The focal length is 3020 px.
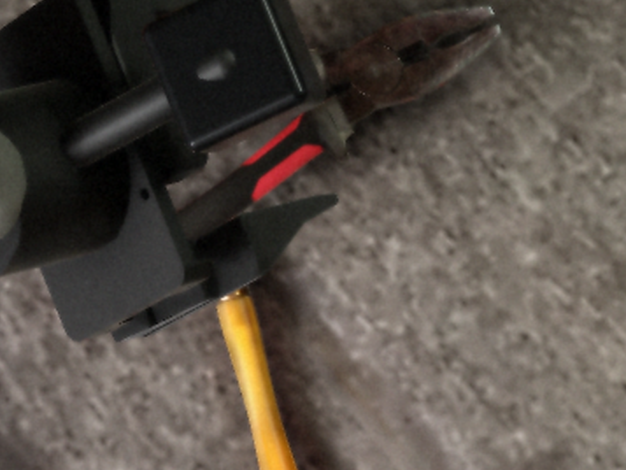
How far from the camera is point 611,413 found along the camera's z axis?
1038 mm

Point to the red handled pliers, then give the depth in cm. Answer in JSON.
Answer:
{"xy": [372, 85], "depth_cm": 103.9}

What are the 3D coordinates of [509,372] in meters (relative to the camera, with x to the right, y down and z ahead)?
(0.068, 0.048, 1.041)

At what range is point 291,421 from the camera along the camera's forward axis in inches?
41.06

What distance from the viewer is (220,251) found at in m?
0.97

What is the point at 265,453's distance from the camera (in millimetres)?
1030

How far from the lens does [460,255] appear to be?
1.05 meters

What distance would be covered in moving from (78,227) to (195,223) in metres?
0.10

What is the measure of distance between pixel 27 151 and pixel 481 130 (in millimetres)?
196

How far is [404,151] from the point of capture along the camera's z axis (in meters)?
1.05

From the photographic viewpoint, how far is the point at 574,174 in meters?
1.05

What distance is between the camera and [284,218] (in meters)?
0.98

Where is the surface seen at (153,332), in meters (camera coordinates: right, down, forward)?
(-0.053, 0.032, 0.996)
